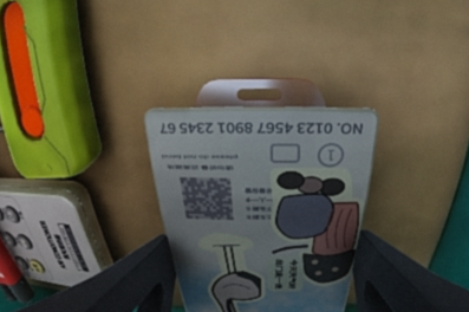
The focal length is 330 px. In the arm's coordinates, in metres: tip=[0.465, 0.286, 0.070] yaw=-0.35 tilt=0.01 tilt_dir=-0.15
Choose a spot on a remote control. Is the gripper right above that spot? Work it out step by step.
Remote control: at (49, 218)
Where the gripper would land: (263, 194)
Offset right in the image ~ -0.086 m
Offset up in the image ~ -0.004 m
Image right, in the arm's axes = (cos(yaw), sin(yaw)) = (cos(-0.35), sin(-0.35)) = (0.939, -0.343)
Image up, in the arm's axes = (-sin(yaw), cos(yaw)) = (0.343, 0.939)
Move = offset right * image right + offset up * image up = -0.086 * (0.939, -0.343) + (-0.004) * (0.343, 0.939) = (-0.082, 0.026) m
Goal = tip + move = (0.465, 0.286) + (-0.082, 0.026) = (0.383, 0.312) m
Length of the move = sqrt((-0.082)**2 + 0.026**2) = 0.086 m
Lined up (within 0.02 m)? 0.086 >= 0.02, so no
